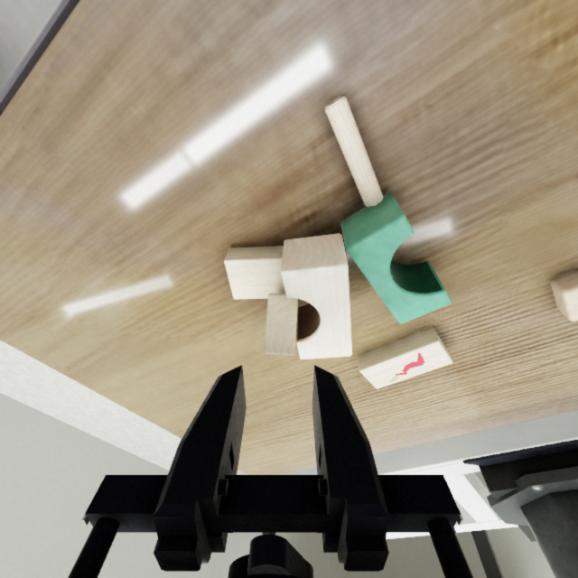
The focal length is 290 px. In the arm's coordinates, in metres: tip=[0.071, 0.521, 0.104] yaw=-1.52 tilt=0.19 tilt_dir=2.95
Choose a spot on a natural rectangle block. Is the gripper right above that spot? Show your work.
Natural rectangle block: at (282, 345)
Where the gripper would land: (281, 353)
Offset right in the image ≈ 0.001 m
Offset up in the image ≈ 0.007 m
Image right, in the arm's axes = (cos(yaw), sin(yaw)) = (cos(-1.52), sin(-1.52)) = (0.051, -0.999)
Image up, in the arm's axes = (-sin(yaw), cos(yaw)) = (0.999, 0.051)
Move = offset right × image right + offset up × image up = 0.001 × (0.051, -0.999) + 0.007 × (0.999, 0.051) = (0.007, -0.001) m
Target = tip + move = (0.071, 0.521) + (0.007, -0.001) = (0.078, 0.520) m
Length of the move = √(0.007² + (-0.001)²) = 0.007 m
Lined up (within 0.02 m)? 0.007 < 0.02, so yes
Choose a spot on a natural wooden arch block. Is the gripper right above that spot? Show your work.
Natural wooden arch block: at (325, 316)
Where the gripper would land: (281, 353)
Offset right in the image ≈ 0.021 m
Offset up in the image ≈ 0.012 m
Image right, in the arm's axes = (cos(yaw), sin(yaw)) = (cos(-1.52), sin(-1.52)) = (0.051, -0.999)
Image up, in the arm's axes = (-sin(yaw), cos(yaw)) = (0.999, 0.051)
Move = offset right × image right + offset up × image up = 0.021 × (0.051, -0.999) + 0.012 × (0.999, 0.051) = (0.013, -0.020) m
Target = tip + move = (0.071, 0.521) + (0.013, -0.020) = (0.084, 0.501) m
Length of the move = √(0.013² + (-0.020)²) = 0.024 m
Lined up (within 0.02 m)? 0.024 ≥ 0.02, so no
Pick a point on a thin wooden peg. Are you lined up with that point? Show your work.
Thin wooden peg: at (371, 198)
Where the gripper would land: (281, 353)
Offset right in the image ≈ 0.040 m
Offset up in the image ≈ 0.057 m
Image right, in the arm's axes = (cos(yaw), sin(yaw)) = (cos(-1.52), sin(-1.52)) = (0.051, -0.999)
Image up, in the arm's axes = (-sin(yaw), cos(yaw)) = (0.999, 0.051)
Move = offset right × image right + offset up × image up = 0.040 × (0.051, -0.999) + 0.057 × (0.999, 0.051) = (0.059, -0.037) m
Target = tip + move = (0.071, 0.521) + (0.059, -0.037) = (0.130, 0.484) m
Length of the move = √(0.059² + (-0.037)²) = 0.070 m
Lined up (within 0.02 m)? 0.070 ≥ 0.02, so no
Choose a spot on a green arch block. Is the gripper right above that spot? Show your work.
Green arch block: at (378, 234)
Where the gripper would land: (281, 353)
Offset right in the image ≈ 0.042 m
Offset up in the image ≈ 0.049 m
Image right, in the arm's axes = (cos(yaw), sin(yaw)) = (cos(-1.52), sin(-1.52)) = (0.051, -0.999)
Image up, in the arm's axes = (-sin(yaw), cos(yaw)) = (0.999, 0.051)
Move = offset right × image right + offset up × image up = 0.042 × (0.051, -0.999) + 0.049 × (0.999, 0.051) = (0.051, -0.039) m
Target = tip + move = (0.071, 0.521) + (0.051, -0.039) = (0.122, 0.482) m
Length of the move = √(0.051² + (-0.039)²) = 0.064 m
Lined up (within 0.02 m)? 0.064 ≥ 0.02, so no
